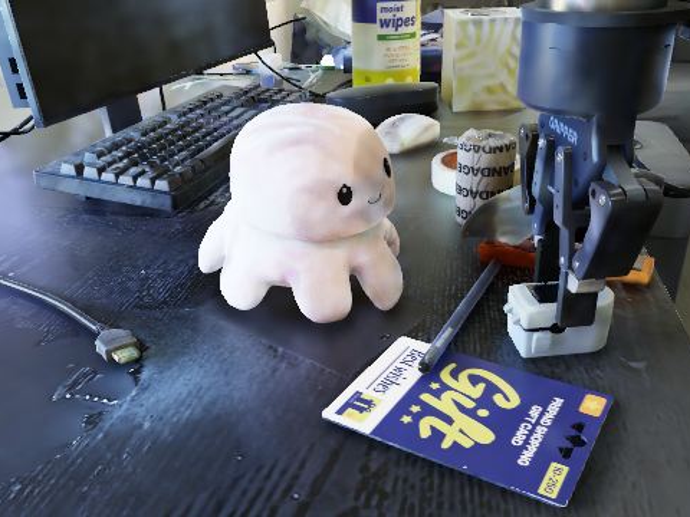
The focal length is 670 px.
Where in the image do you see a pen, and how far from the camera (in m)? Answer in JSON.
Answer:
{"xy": [456, 316], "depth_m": 0.431}

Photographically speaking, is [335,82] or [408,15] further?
[335,82]

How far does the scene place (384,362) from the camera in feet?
1.316

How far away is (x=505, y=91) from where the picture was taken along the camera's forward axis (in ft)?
3.125

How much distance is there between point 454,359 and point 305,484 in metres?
0.128

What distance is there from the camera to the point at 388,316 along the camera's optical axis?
0.456 metres

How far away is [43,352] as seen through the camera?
438 millimetres

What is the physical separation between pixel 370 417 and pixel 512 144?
0.295 metres

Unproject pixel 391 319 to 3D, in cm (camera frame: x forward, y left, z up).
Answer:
(45.2, -3.2, -4.2)

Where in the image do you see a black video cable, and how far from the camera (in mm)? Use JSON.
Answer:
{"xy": [127, 349], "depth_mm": 420}

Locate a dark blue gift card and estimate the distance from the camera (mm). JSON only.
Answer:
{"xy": [485, 422], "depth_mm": 347}

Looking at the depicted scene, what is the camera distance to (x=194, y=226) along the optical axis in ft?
2.036

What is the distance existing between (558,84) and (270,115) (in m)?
0.198

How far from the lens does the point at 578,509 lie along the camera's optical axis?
0.972ft

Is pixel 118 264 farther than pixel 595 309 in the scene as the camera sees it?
Yes

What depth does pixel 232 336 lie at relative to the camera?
0.443m

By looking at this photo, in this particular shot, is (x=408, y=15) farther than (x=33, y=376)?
Yes

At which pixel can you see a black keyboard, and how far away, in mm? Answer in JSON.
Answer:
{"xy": [204, 132], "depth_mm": 785}

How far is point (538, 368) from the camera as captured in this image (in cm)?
39.3

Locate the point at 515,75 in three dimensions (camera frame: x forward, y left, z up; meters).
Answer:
(0.943, -0.243, 0.262)

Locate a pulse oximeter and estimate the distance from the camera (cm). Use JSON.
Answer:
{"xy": [539, 312], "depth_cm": 38.6}

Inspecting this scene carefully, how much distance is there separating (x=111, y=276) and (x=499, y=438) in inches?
13.35
